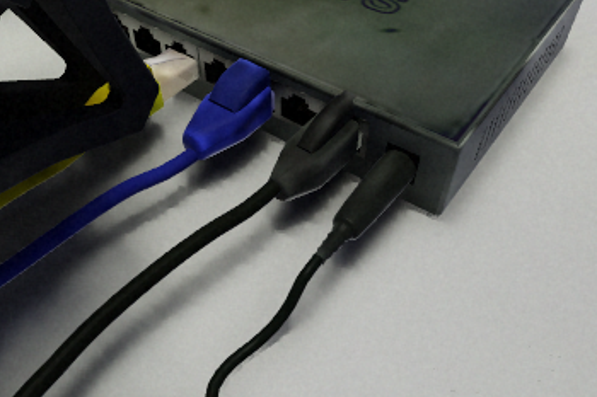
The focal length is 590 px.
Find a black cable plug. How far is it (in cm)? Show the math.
Pixel: (323, 147)
Opposite edges: (300, 129), (338, 170)
Span in pixels = sqrt((338 - 300)^2 + (170 - 129)^2) = 56 px
Actual span: about 1.4 cm
Distance = focal length * actual span / span in pixels = 590 * 1.4 / 56 = 14.8 cm
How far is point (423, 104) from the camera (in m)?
0.144
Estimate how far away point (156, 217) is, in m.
0.154
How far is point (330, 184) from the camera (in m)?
0.161
